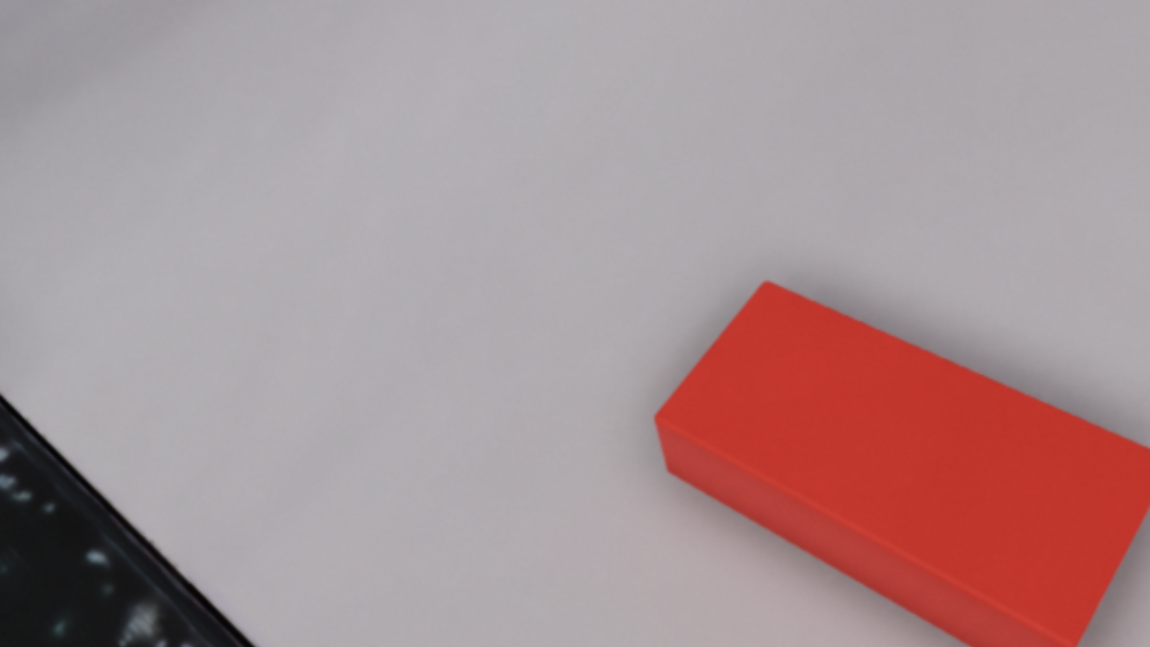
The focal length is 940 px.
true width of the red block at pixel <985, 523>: 1.1 in
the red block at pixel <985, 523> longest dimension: 1.9 in
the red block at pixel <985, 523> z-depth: 3.8 in
